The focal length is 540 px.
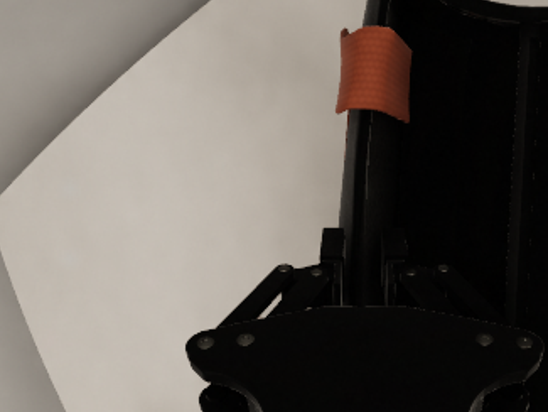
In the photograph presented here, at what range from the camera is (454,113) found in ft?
0.60

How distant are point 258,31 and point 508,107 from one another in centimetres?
25.3

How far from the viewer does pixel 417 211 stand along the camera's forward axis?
0.20 metres

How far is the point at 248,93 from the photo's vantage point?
37.9 cm

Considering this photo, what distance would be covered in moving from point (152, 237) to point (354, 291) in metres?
0.28

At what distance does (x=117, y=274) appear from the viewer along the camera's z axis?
1.454 ft

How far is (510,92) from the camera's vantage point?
0.511 feet

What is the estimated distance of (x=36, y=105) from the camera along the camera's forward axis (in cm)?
45.1

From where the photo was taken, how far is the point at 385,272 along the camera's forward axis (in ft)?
0.56

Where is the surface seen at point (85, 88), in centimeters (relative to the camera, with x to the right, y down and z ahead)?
(-17.7, -10.5, 46.9)

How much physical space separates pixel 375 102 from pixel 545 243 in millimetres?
71

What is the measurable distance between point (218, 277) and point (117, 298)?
0.356 ft

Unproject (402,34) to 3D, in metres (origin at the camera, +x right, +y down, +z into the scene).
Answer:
(0.045, -0.062, 0.182)

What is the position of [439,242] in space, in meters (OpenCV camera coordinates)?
(0.061, 0.014, 0.194)

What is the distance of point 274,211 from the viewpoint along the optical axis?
37.3 cm

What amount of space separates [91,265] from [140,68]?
175 mm

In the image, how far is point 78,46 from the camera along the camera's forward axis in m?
0.41
